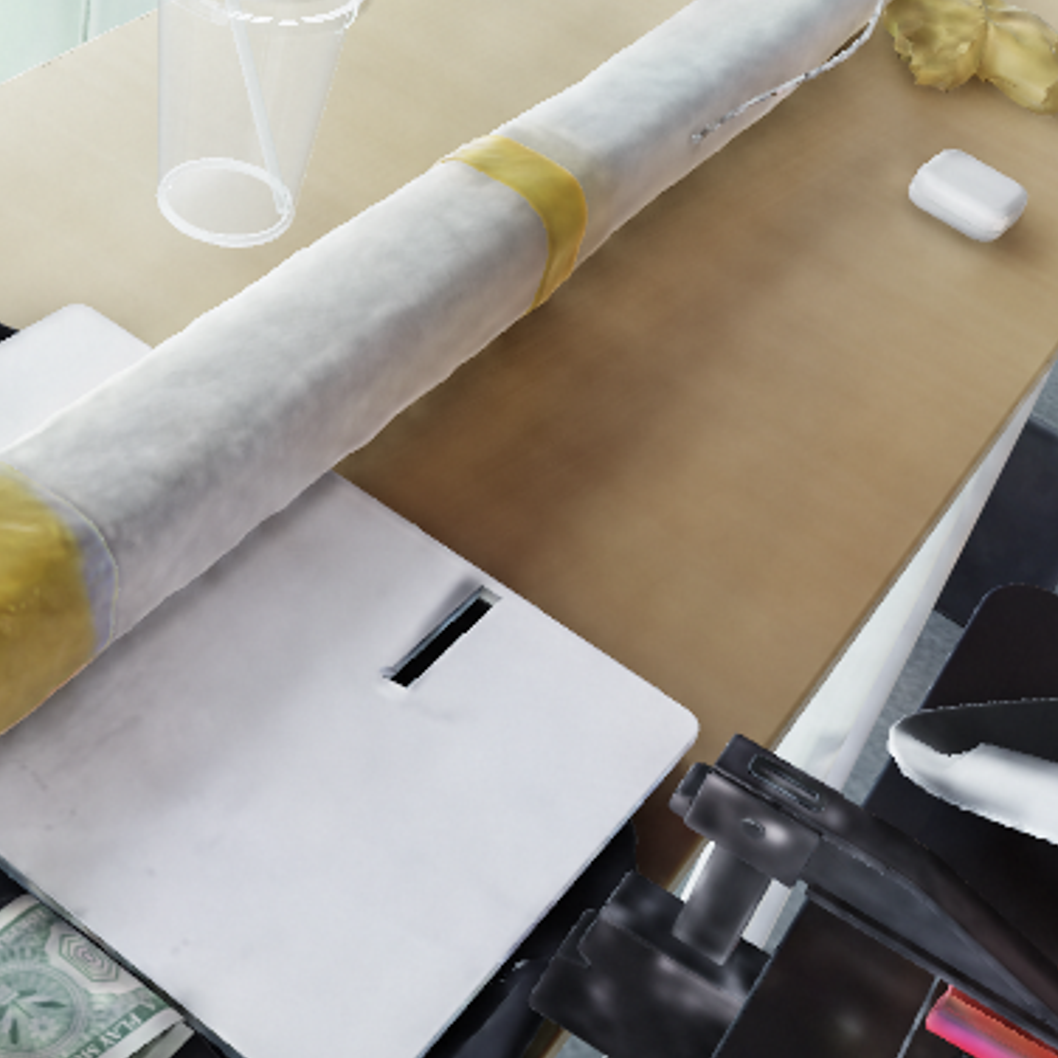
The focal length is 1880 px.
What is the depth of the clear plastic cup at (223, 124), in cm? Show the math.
Physical size ≈ 6.6 cm
Edge pixels: (158, 113), (314, 141)
Apparent size = √((314 - 158)² + (141 - 113)²) = 158 px
Distance = focal length × physical size / apparent size = 1880 × 6.6 / 158 = 78.5 cm
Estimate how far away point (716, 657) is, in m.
0.70
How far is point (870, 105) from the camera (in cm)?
103.5
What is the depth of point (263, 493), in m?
0.64
